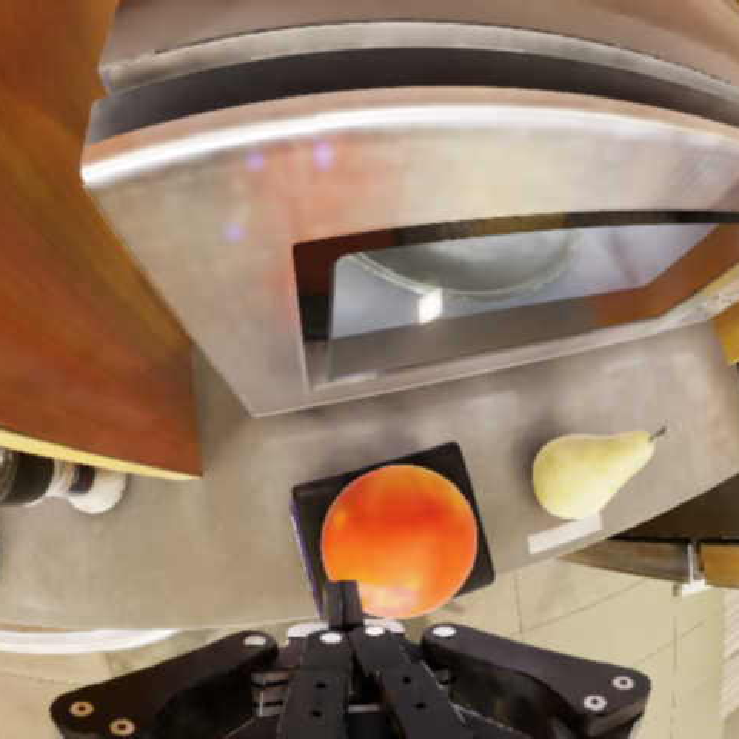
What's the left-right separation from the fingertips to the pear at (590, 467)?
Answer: right 17.7 cm
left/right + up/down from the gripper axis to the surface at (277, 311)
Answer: left 2.3 cm / up 10.5 cm
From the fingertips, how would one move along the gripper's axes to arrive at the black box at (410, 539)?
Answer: right 3.7 cm / up 0.5 cm / forward 5.5 cm
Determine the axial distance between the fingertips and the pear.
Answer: about 10.5 cm
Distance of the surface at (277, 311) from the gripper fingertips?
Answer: about 10.8 cm
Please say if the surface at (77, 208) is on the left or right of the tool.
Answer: left
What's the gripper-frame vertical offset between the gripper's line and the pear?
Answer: up 2.4 cm
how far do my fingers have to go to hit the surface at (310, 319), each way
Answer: left 1.1 cm / up 10.4 cm / forward 1.9 cm
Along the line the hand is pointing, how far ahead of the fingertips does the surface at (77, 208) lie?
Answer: about 1.8 cm
